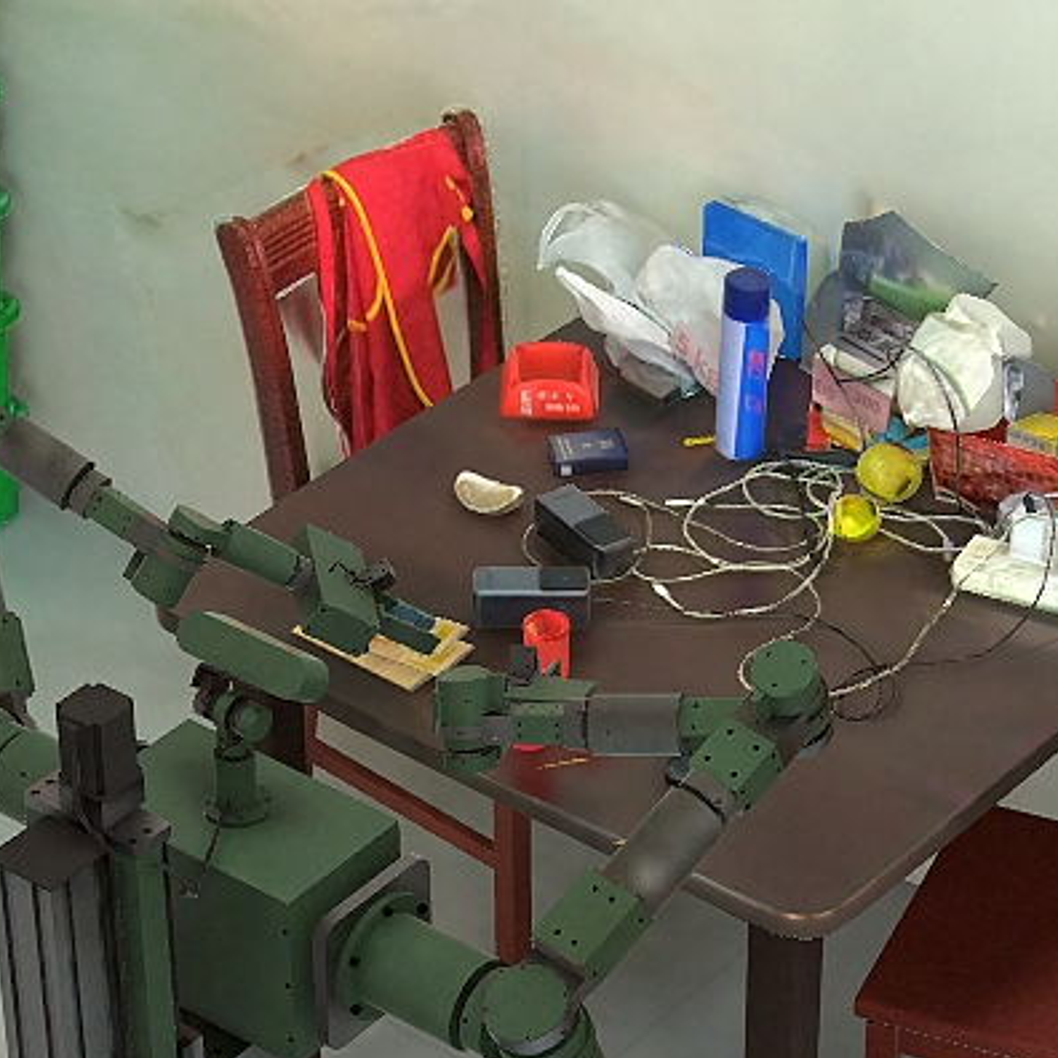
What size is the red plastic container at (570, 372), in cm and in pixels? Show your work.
Physical size ≈ 11.3 cm
Opposite edges: (502, 380), (598, 380)
Size in pixels = 598 - 502 = 96 px
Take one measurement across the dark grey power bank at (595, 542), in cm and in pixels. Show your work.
Physical size ≈ 13.7 cm
Opposite edges: (539, 496), (630, 571)
Size in pixels = √((630 - 539)² + (571 - 496)²) = 118 px
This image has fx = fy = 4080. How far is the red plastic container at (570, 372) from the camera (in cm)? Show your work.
Depth = focal length × physical size / size in pixels = 4080 × 11.3 / 96 = 480.2 cm
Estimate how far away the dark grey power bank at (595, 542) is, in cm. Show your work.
Depth = focal length × physical size / size in pixels = 4080 × 13.7 / 118 = 473.7 cm
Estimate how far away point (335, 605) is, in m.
4.17
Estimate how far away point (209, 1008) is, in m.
3.94
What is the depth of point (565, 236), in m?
4.93
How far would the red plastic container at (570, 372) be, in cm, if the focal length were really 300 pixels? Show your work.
Depth = focal length × physical size / size in pixels = 300 × 11.3 / 96 = 35.3 cm
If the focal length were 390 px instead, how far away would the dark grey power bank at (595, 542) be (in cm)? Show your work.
Depth = focal length × physical size / size in pixels = 390 × 13.7 / 118 = 45.3 cm
